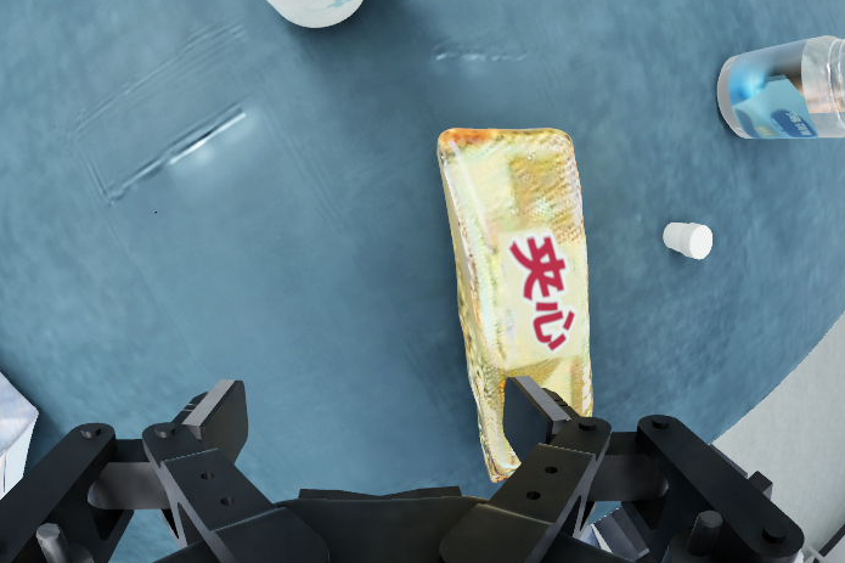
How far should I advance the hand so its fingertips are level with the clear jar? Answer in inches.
1.5

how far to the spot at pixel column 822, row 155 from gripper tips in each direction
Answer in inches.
right: 15.4; up: 4.5; forward: 4.0

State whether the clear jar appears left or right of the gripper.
right

